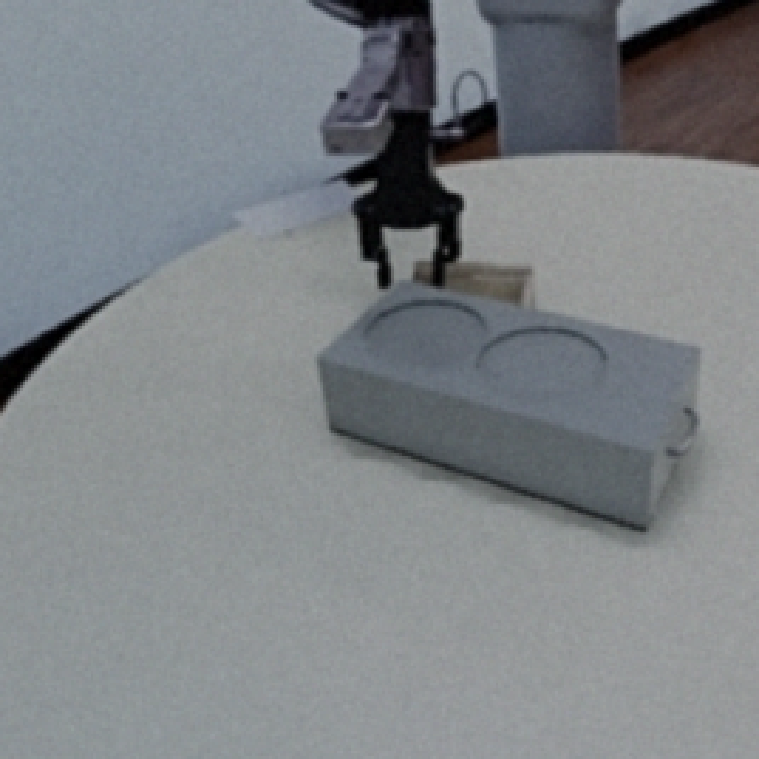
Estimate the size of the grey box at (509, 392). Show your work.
Physical size ≈ 26.3 cm
Endpoints: (333, 342), (690, 444)
Size in pixels = √((690 - 333)² + (444 - 342)²) = 371 px
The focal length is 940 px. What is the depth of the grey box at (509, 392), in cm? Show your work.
Distance from the camera = focal length × physical size / size in pixels = 940 × 26.3 / 371 = 66.6 cm
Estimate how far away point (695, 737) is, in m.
0.45
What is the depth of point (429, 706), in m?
0.49
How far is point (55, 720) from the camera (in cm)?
52.2
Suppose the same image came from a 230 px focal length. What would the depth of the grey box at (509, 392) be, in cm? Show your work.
Distance from the camera = focal length × physical size / size in pixels = 230 × 26.3 / 371 = 16.3 cm
